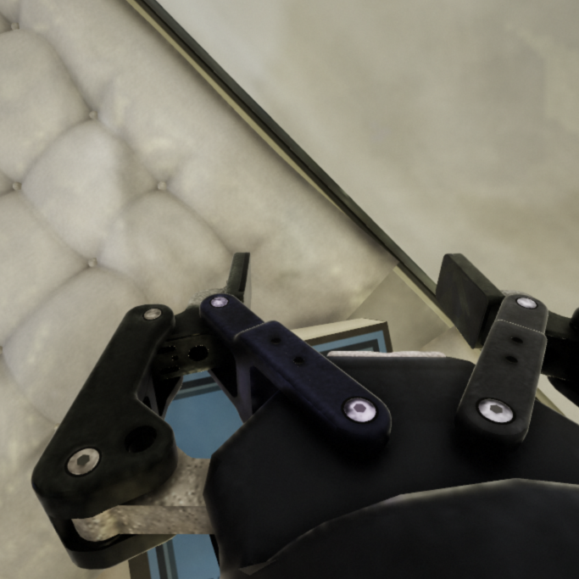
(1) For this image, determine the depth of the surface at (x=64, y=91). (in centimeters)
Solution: I'd estimate 23.9 centimeters.
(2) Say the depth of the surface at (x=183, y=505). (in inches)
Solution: Roughly 2.7 inches from the viewpoint.
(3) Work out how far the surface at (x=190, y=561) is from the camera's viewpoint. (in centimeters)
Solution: Somewhere near 18.1 centimeters.
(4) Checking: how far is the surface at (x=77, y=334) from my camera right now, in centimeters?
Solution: Somewhere near 22.0 centimeters.
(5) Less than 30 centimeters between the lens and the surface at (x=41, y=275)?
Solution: yes
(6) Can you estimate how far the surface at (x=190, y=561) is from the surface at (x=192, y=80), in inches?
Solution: Around 10.9 inches.
